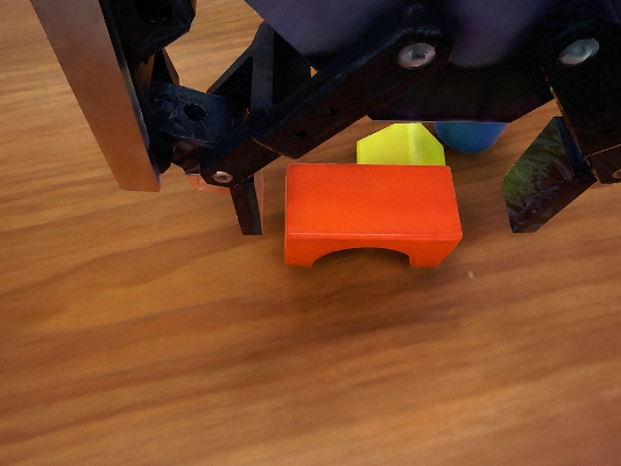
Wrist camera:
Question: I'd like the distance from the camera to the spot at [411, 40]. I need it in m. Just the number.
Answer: 0.068

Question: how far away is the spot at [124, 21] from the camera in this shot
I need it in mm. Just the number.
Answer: 67

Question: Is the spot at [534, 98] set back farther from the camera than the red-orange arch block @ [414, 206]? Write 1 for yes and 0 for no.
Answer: 0

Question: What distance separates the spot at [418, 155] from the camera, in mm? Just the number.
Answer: 178

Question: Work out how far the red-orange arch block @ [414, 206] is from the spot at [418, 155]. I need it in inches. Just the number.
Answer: 1.2

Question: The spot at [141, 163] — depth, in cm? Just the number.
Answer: 9.7

